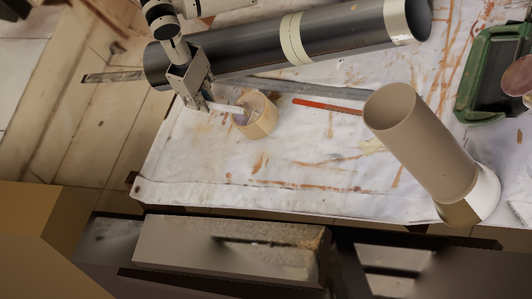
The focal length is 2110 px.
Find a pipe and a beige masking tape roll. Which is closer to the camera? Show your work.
Pipe: pixel (453, 196), depth ≈ 377.1 cm
Beige masking tape roll: pixel (252, 97), depth ≈ 424.7 cm
Comparison: 377.1 < 424.7
Closer: pipe
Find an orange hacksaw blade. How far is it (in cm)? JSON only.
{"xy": [300, 102], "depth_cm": 421.4}
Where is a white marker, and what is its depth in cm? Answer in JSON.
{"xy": [215, 106], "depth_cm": 423.1}
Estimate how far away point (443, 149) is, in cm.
369.4
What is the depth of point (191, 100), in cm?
415.6
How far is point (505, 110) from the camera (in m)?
3.906
